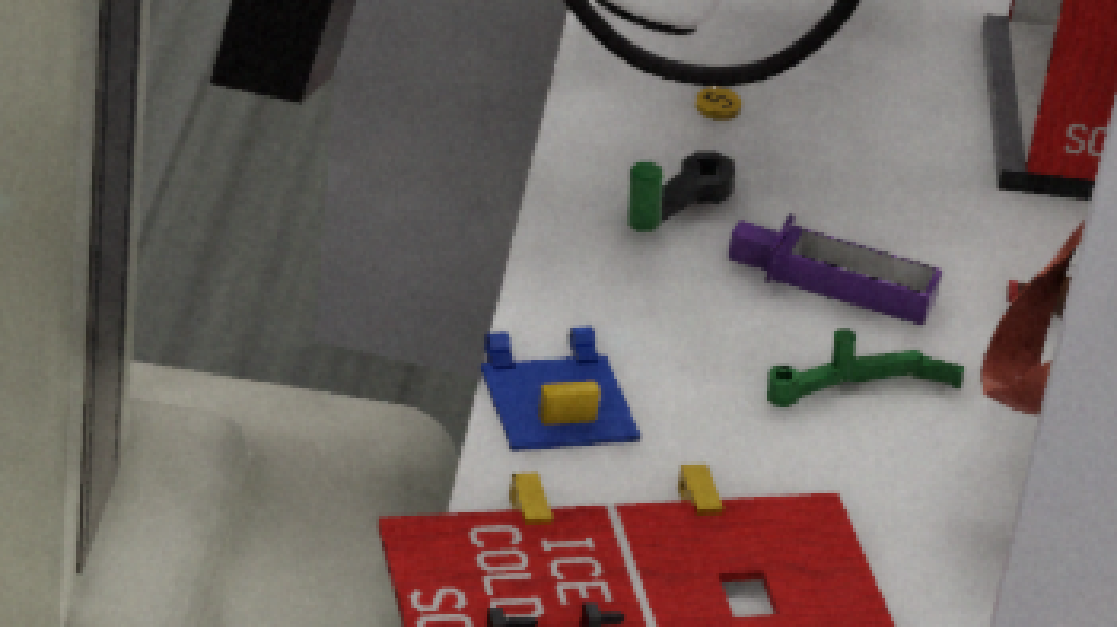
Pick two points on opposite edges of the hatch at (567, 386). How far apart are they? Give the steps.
Real size ≈ 5.9 cm
Endpoints: (490, 392), (616, 383)
Apparent size = √((616 - 490)² + (392 - 383)²) = 126 px
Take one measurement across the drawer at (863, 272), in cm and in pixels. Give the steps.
Real size ≈ 10.2 cm
Endpoints: (732, 235), (938, 293)
Apparent size = √((938 - 732)² + (293 - 235)²) = 214 px
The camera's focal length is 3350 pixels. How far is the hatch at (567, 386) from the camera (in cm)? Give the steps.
Depth = focal length · real size / apparent size = 3350 · 5.9 / 126 = 156.9 cm
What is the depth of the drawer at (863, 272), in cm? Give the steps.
Depth = focal length · real size / apparent size = 3350 · 10.2 / 214 = 159.7 cm
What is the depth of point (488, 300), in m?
2.688
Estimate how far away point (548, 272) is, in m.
1.607
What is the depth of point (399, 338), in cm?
273.2
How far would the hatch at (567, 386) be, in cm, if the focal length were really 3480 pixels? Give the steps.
Depth = focal length · real size / apparent size = 3480 · 5.9 / 126 = 163.0 cm
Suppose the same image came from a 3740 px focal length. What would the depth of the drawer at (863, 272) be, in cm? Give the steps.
Depth = focal length · real size / apparent size = 3740 · 10.2 / 214 = 178.3 cm
